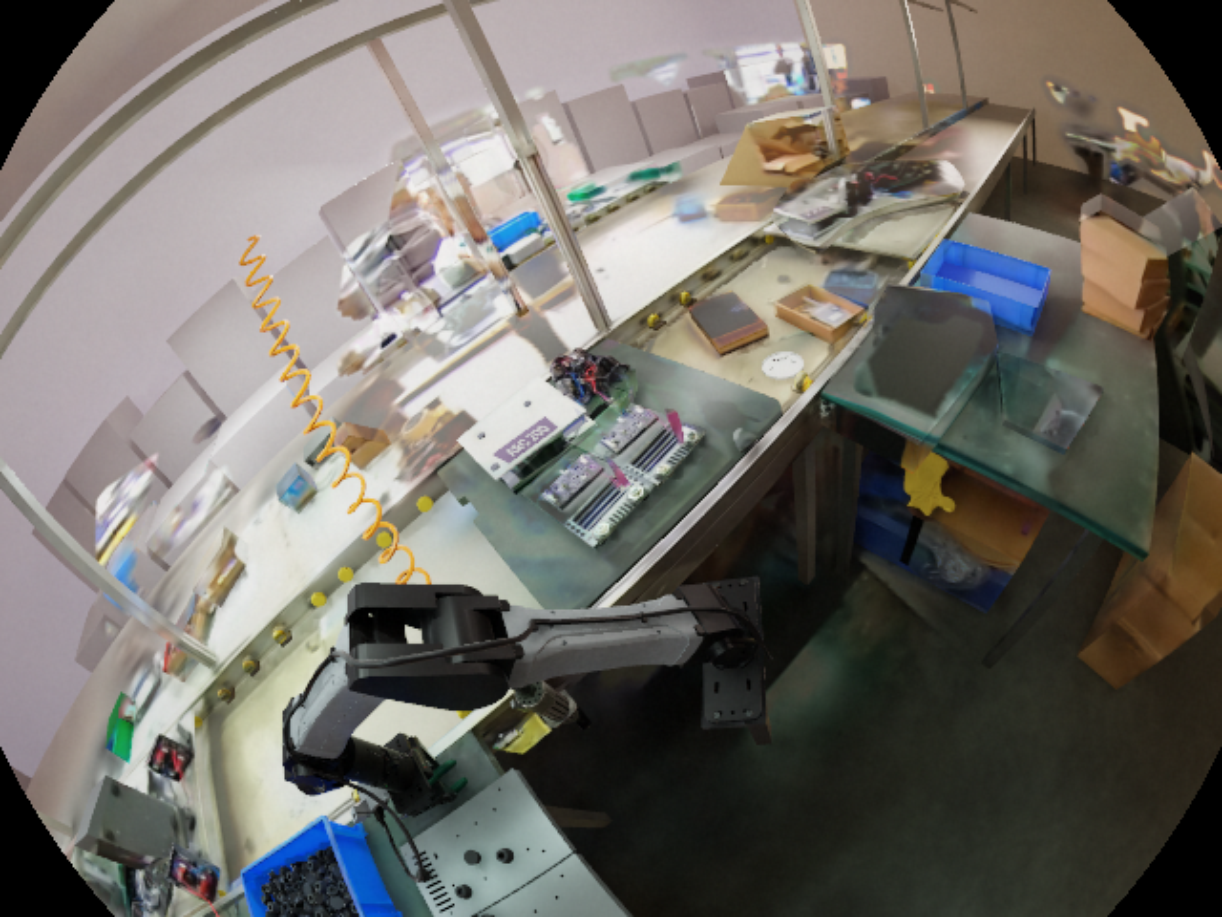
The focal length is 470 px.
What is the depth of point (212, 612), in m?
1.016
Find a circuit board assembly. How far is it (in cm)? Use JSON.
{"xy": [652, 455], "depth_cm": 84.0}
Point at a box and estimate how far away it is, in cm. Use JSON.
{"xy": [734, 319], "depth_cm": 116.1}
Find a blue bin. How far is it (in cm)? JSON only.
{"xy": [982, 276], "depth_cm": 89.1}
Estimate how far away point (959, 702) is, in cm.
88.9
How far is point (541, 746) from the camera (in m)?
1.243
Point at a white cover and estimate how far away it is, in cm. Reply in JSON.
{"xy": [535, 436], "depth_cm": 94.5}
